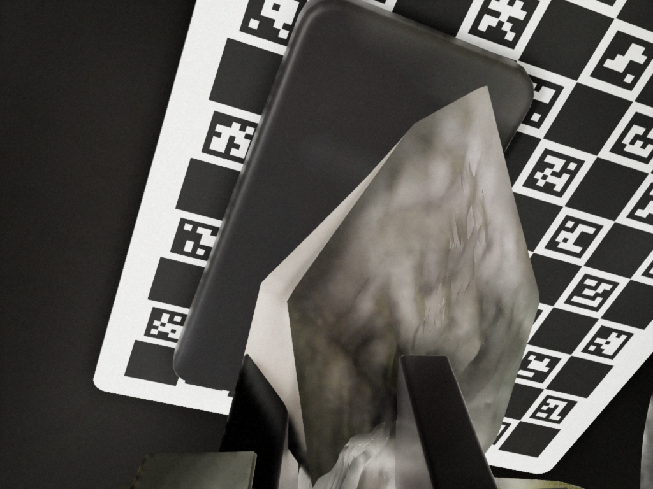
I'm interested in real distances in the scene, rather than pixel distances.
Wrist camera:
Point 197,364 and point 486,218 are 171mm apart.
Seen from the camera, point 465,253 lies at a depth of 118mm.
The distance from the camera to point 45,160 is 234mm.
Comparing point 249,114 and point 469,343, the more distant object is point 249,114.
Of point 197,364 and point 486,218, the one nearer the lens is point 486,218.
